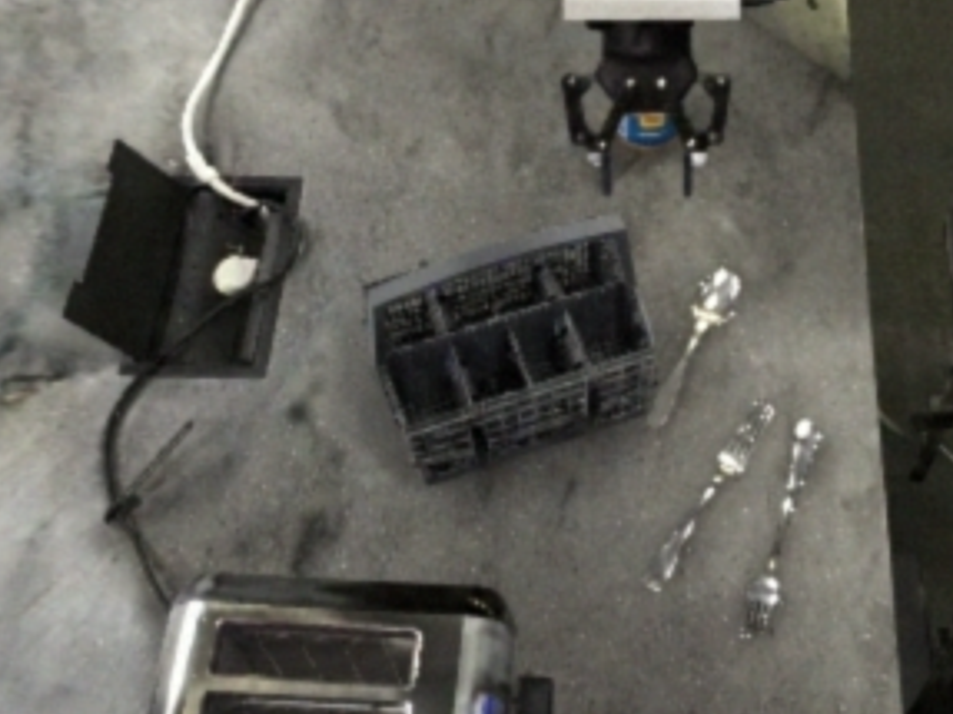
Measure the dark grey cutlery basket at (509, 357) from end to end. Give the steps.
Real size ~ 23.1 cm
Opposite edges: (382, 386), (643, 307)
Size in pixels = sqrt((643 - 382)**2 + (386 - 307)**2) = 273 px
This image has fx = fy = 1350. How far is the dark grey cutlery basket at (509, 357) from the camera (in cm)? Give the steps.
Depth = focal length * real size / size in pixels = 1350 * 23.1 / 273 = 114.2 cm
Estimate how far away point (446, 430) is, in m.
1.085
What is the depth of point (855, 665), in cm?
107.7
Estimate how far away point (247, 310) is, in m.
1.303
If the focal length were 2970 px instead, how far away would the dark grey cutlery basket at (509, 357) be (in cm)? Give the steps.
Depth = focal length * real size / size in pixels = 2970 * 23.1 / 273 = 251.3 cm
